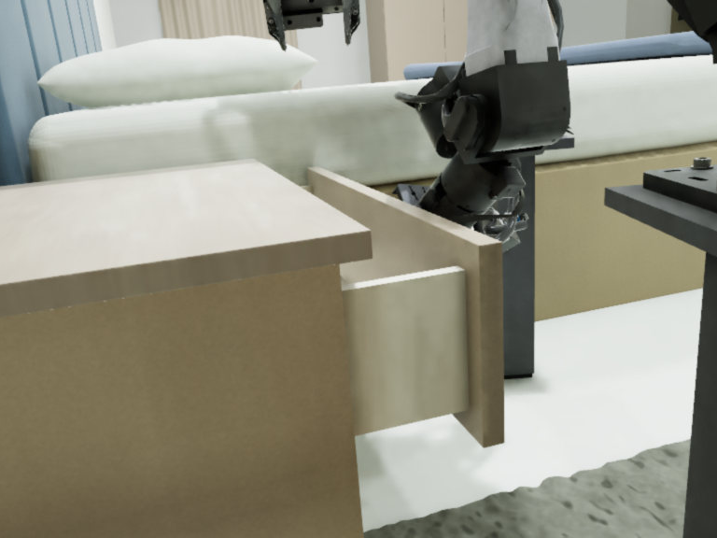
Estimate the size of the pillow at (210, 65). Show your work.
Physical size: about 42.7 cm
Endpoints: (38, 80), (311, 57)
Size in the image = sqrt((311 - 38)^2 + (80 - 57)^2) = 274 px
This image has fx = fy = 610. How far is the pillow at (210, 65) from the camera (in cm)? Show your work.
Distance from the camera = focal length * physical size / size in the image = 610 * 42.7 / 274 = 95.1 cm
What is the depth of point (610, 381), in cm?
87.9
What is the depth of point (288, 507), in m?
0.420
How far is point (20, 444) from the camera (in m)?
0.358
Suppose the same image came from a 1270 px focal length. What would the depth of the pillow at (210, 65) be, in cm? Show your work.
Distance from the camera = focal length * physical size / size in the image = 1270 * 42.7 / 274 = 197.9 cm
